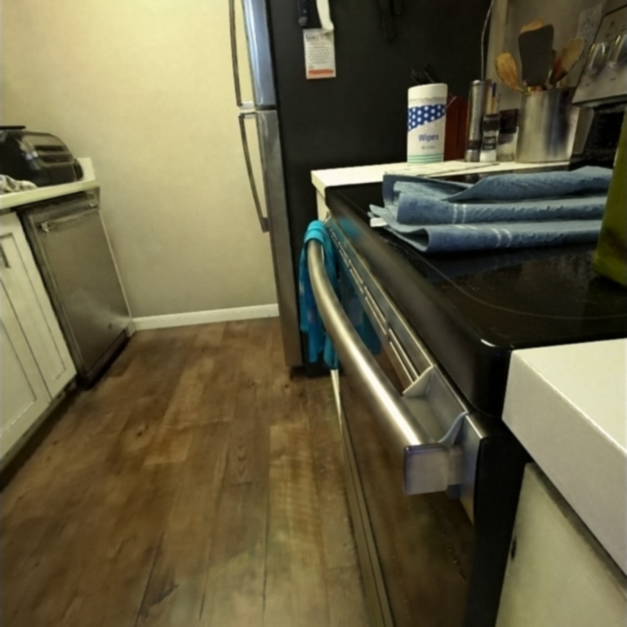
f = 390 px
Operator: closer to camera: the steel utensil holder at (x=542, y=108) or the blue towel at (x=544, y=223)?
[a] the blue towel
[b] the steel utensil holder
Robot: a
Operator: how far between the spot at pixel (x=482, y=6) and the wooden utensils at (x=501, y=64)
[a] 0.517 meters
[b] 0.255 meters
Robot: a
Operator: Tell me the distance from the camera to the wooden utensils at (x=501, y=64).
[a] 2.030 meters
[b] 0.946 meters
Robot: b
Operator: Checking: how far is the white utensil at (x=328, y=20) from my camera right now?
[a] 1.229 meters
[b] 0.689 meters
[c] 0.386 meters
Robot: a
Operator: How far off is the steel utensil holder at (x=542, y=108) from the wooden spoon at (x=574, y=51)?
[a] 0.125 meters
[b] 0.212 meters
Robot: a
Operator: The small spice container at (x=490, y=121) nearer to the lens than the wooden spoon at (x=574, y=51)?
[a] Yes
[b] No
Robot: b
Operator: The spot at pixel (x=546, y=552) is how far from the camera?
[a] 0.094 meters
[b] 0.183 meters
[c] 0.356 meters
[d] 0.691 meters
Robot: b
